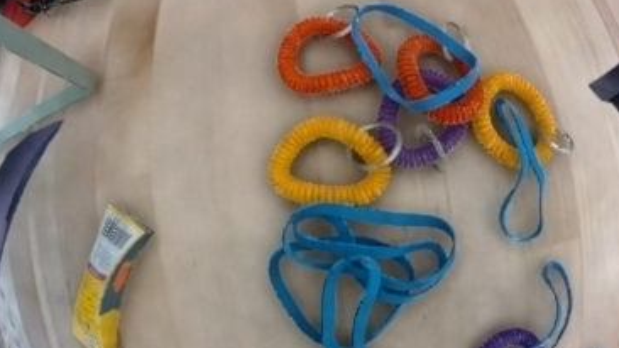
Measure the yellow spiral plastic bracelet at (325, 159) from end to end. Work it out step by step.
Physical size ≈ 5.2 cm
Edge pixels: (270, 158), (388, 162)
Size in the image = √((388 − 270)² + (162 − 158)²) = 118 px
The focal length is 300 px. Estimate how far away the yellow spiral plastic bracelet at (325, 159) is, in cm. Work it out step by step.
Distance = focal length × physical size / size in the image = 300 × 5.2 / 118 = 13.2 cm
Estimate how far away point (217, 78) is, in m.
0.144
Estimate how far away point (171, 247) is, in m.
0.138
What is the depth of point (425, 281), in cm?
11.8
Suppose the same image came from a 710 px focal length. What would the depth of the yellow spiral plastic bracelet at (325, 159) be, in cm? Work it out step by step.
Distance = focal length × physical size / size in the image = 710 × 5.2 / 118 = 31.3 cm
